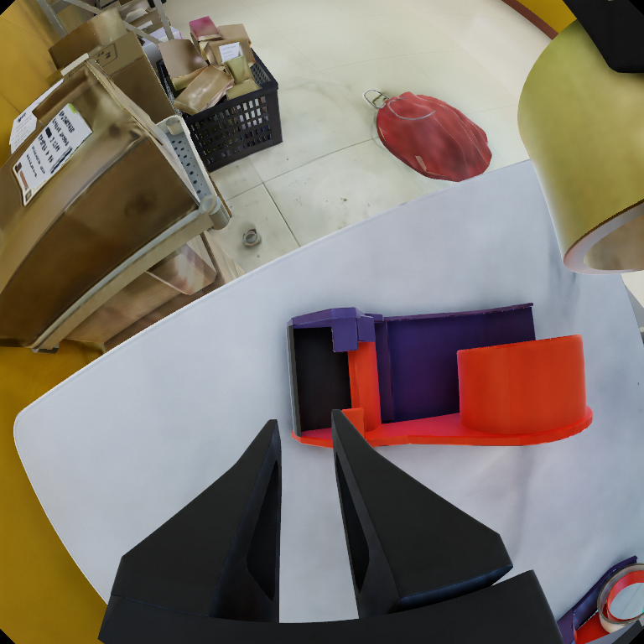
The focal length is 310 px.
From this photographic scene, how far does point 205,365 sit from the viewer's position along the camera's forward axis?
183mm

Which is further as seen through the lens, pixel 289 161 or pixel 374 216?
pixel 289 161

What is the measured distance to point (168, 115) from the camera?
474 millimetres

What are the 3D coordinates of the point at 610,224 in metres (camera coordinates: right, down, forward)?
(0.059, -0.020, 0.040)

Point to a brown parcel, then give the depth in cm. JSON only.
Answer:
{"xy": [179, 70], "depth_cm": 69.9}

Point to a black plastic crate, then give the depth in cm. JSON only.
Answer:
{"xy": [267, 90], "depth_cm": 74.4}

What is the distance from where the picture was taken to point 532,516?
174 mm

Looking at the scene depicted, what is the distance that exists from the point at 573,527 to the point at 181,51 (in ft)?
4.702

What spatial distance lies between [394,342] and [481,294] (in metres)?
0.076

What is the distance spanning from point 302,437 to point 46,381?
44.5 cm

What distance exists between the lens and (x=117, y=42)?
32.1 centimetres

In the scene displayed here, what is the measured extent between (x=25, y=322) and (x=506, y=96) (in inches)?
81.77

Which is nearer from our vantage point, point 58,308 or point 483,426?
point 483,426

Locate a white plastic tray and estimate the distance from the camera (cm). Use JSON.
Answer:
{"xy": [169, 127], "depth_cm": 36.1}

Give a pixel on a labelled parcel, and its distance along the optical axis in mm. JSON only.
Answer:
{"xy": [236, 47], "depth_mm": 696}

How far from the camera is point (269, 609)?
0.186ft

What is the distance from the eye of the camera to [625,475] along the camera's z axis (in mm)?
179

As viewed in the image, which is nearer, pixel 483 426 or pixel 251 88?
pixel 483 426

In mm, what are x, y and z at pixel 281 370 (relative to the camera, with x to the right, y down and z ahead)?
(-25, 29, 184)

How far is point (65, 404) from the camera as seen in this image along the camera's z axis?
17.3cm

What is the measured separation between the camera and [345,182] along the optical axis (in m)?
1.021
